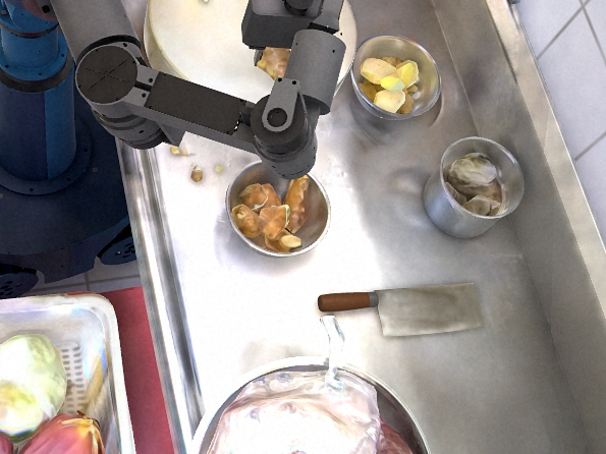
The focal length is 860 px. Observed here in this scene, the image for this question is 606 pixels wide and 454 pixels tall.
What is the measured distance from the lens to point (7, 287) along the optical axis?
2.028 meters

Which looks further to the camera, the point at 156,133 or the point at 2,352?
the point at 2,352

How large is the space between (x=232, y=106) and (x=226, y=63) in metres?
0.432

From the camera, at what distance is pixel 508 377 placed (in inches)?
57.96

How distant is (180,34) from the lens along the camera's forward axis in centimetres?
147.9

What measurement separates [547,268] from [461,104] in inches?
14.71

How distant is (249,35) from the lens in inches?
52.77

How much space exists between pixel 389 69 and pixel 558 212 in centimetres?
40.4

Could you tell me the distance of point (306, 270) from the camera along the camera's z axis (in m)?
1.454

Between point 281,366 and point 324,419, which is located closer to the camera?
point 324,419

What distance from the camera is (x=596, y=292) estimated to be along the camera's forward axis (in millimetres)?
1391

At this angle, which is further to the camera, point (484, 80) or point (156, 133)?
point (484, 80)

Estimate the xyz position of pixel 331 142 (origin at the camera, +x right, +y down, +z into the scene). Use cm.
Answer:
(5.2, -15.4, 156.7)

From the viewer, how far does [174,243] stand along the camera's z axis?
1413 mm

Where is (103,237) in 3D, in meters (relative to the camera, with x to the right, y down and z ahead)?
(-0.463, 0.025, 2.005)

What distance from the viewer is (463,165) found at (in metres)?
1.521

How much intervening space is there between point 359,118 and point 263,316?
433 mm

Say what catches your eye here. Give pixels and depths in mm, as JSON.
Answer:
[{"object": "pale green cabbage", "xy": [12, 401], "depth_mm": 1398}, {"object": "steel canister", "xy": [453, 212], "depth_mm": 1483}, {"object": "small steel bowl", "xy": [398, 45], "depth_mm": 1622}, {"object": "steel cleaver", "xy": [461, 313], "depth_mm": 1492}]
